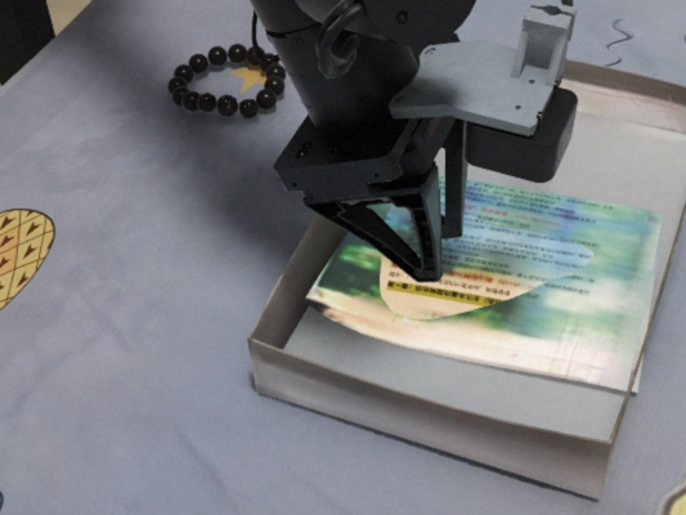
Is the spot at pixel (460,426) in excess of 41 cm from the lens? Write 1 for yes and 0 for no.
1
The grey cardboard box lid at (496,422) — depth? No need to be exact.
52 cm
From where this photo was taken, how far away is the spot at pixel (561,439)? No need to be exact.
52 cm
